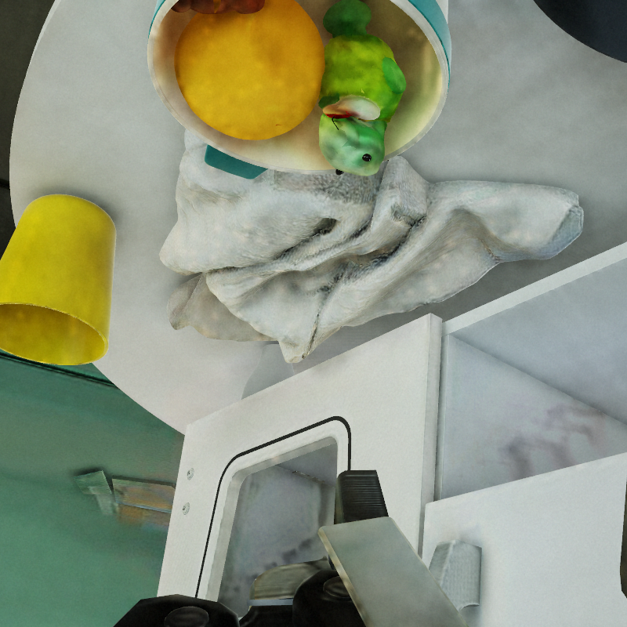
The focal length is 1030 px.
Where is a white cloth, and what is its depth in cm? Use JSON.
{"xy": [293, 226], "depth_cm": 53.8}
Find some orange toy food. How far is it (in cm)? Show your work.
Position in the image: (262, 52)
Opposite edges: (178, 85), (324, 58)
Apparent size = √((324 - 178)² + (85 - 58)²) = 148 px
Actual size ≈ 6.3 cm
Distance from the camera = focal length × actual size / apparent size = 1030 × 6.3 / 148 = 43.8 cm
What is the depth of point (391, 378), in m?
0.57
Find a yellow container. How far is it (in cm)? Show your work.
Position in the image: (34, 320)
Opposite edges: (27, 359), (100, 207)
Apparent size = √((100 - 27)² + (359 - 207)²) = 169 px
Actual size ≈ 10.3 cm
Distance from the camera = focal length × actual size / apparent size = 1030 × 10.3 / 169 = 62.8 cm
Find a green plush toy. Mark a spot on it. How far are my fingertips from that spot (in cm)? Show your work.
Where the fingertips would meet: pixel (502, 522), depth ≈ 17.0 cm
Green plush toy: pixel (357, 71), depth ≈ 44.3 cm
Ahead = object depth - fingertip depth = 44.3 - 17.0 = 27.3 cm
Right of the fingertips ≈ -1.6 cm
Down from the fingertips ≈ -13.8 cm
Total distance = √(ahead² + right² + down²) = √(27.3² + (-1.6)² + (-13.8)²) = 30.6 cm
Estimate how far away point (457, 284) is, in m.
0.60
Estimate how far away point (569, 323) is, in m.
0.54
